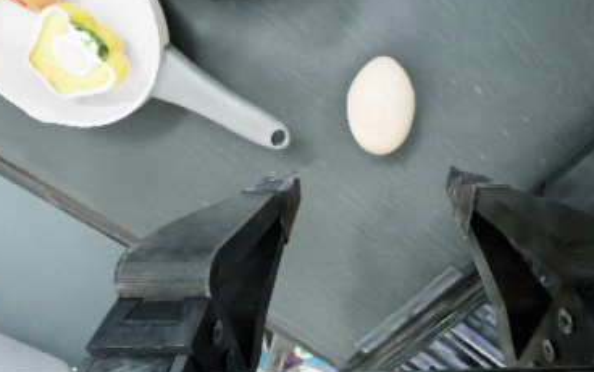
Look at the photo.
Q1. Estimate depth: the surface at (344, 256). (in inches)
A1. The depth is 11.7 in.

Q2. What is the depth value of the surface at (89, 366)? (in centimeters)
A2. Estimated at 7.0 cm.

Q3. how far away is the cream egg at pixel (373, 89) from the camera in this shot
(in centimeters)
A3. 19.2 cm or so.

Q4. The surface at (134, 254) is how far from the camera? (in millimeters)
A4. Depth: 80 mm.

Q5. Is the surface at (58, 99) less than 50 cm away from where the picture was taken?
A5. Yes

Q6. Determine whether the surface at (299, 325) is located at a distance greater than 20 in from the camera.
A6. No

